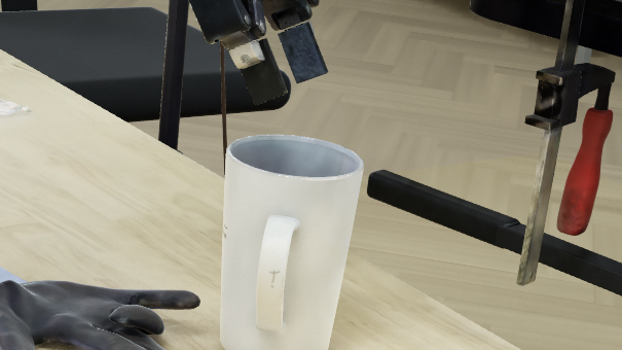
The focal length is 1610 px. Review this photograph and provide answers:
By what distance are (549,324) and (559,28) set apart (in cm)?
175.8

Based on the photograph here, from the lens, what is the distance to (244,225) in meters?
0.96

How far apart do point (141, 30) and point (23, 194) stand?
1357mm

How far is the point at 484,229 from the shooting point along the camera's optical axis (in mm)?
1335

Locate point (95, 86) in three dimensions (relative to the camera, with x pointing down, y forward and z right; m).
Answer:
(-0.122, 2.254, -0.300)

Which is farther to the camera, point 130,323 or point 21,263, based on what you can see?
point 21,263

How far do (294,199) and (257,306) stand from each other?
6.6cm

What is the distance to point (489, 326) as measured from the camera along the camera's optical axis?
2.83 m

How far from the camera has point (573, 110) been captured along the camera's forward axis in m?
1.16

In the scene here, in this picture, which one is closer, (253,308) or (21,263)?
(253,308)

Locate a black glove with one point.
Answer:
(34, 307)

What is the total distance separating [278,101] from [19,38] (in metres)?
0.40

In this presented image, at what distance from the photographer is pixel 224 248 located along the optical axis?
3.237ft

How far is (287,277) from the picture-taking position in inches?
37.97

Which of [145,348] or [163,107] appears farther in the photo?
[163,107]

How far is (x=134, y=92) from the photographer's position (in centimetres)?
228.2

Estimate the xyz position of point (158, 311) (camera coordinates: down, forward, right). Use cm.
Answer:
(8.9, 105.5, -9.9)

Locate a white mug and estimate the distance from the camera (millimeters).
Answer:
[284, 316], 974 millimeters

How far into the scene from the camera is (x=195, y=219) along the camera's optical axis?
4.020 ft
